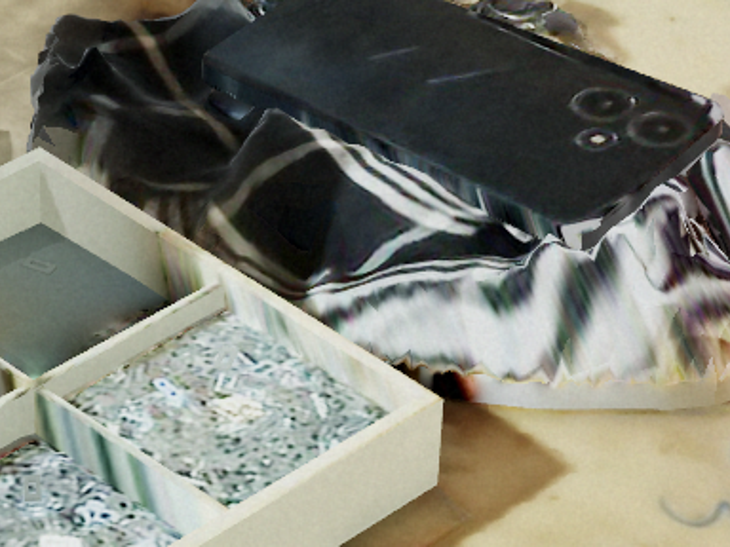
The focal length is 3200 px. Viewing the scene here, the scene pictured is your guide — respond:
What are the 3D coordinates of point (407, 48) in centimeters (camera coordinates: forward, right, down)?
(104.3, 1.4, -7.3)

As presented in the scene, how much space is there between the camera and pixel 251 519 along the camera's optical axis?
0.868m

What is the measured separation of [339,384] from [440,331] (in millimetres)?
43

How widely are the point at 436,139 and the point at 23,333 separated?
14.4 cm

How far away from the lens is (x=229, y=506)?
0.885 metres

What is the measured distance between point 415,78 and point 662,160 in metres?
0.093

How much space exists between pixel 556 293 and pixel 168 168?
14.4cm

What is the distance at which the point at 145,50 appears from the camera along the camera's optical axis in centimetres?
108.6

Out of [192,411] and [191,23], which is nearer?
[192,411]

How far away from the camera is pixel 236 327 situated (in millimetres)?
949

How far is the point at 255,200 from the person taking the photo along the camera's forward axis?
0.992 m

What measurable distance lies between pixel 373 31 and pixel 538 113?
0.248ft

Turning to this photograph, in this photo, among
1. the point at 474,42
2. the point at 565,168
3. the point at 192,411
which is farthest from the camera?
the point at 474,42

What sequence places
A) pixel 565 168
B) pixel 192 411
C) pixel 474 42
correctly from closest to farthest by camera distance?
pixel 192 411, pixel 565 168, pixel 474 42

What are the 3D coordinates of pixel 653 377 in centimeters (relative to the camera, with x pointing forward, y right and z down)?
(95.6, 8.6, 3.1)

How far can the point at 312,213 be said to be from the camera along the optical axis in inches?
38.68

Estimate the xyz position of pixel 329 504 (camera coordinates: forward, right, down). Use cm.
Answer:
(89.2, -1.0, 6.4)

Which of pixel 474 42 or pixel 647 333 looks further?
pixel 474 42

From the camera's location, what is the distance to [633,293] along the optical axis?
3.126 ft

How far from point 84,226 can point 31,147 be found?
0.069m

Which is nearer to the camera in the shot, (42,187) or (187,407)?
(187,407)

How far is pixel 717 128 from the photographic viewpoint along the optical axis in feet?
3.276

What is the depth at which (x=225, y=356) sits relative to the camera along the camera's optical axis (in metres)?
0.937
